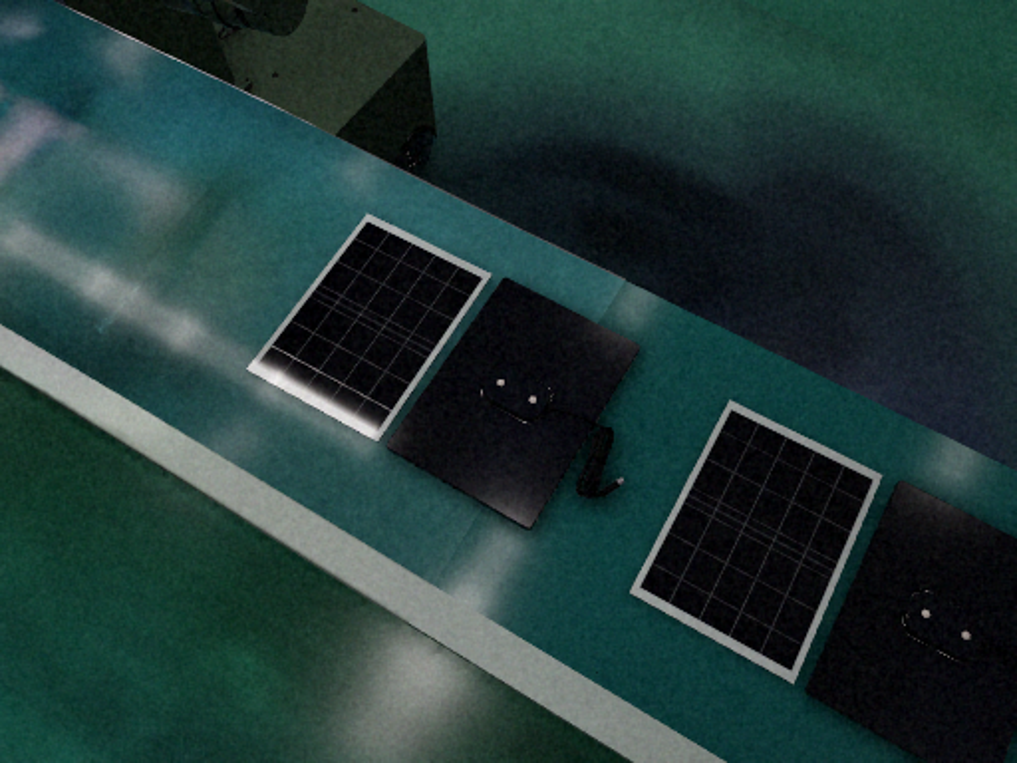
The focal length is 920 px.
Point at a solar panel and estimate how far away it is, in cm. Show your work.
Location: (382, 320)
Edge pixels: (311, 406), (425, 241)
Span in pixels = √((425 - 311)² + (406 - 241)²) = 201 px
True span ≈ 20.7 cm
Depth = focal length × true span / span in pixels = 920 × 20.7 / 201 = 94.7 cm
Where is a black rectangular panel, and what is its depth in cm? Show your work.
Location: (541, 352)
Edge pixels: (447, 359), (609, 453)
Span in pixels = √((609 - 447)² + (453 - 359)²) = 187 px
True span ≈ 17.8 cm
Depth = focal length × true span / span in pixels = 920 × 17.8 / 187 = 87.6 cm
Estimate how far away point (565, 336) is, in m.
0.883
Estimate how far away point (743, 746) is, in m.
0.733
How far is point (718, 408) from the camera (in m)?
0.859
